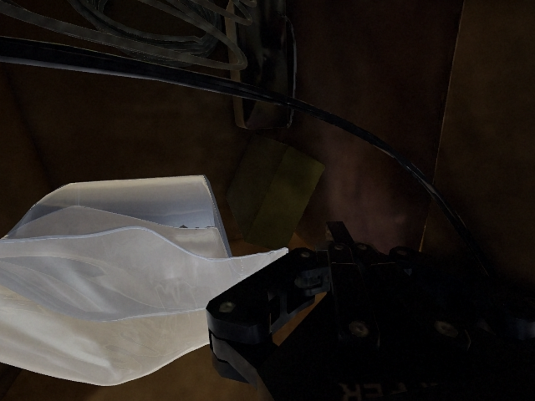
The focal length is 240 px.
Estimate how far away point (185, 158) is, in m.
0.269
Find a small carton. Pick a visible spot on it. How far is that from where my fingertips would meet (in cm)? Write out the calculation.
Where the fingertips would meet: pixel (333, 234), depth ≈ 17.1 cm
Small carton: pixel (275, 185), depth ≈ 18.8 cm
Forward = object depth − fingertip depth = 18.8 − 17.1 = 1.7 cm
Right of the fingertips ≈ -4.3 cm
Down from the fingertips ≈ -3.6 cm
Straight-line distance = √(forward² + right² + down²) = √(1.7² + (-4.3)² + (-3.6)²) = 5.9 cm
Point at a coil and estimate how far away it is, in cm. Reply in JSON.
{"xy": [127, 44], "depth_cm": 9.4}
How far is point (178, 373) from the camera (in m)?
0.156
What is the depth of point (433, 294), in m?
0.113
